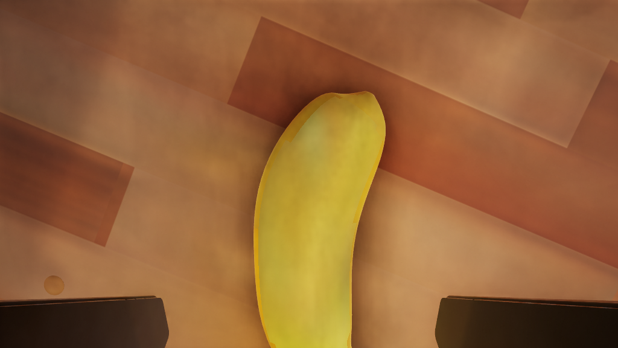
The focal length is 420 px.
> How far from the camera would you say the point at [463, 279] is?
14.5cm.
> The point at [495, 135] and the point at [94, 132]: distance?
13.3cm.
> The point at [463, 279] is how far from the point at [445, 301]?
6.0cm.
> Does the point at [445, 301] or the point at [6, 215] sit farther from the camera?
The point at [6, 215].
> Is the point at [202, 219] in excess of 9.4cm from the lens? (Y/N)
Y.
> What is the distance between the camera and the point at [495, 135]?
13.9cm.
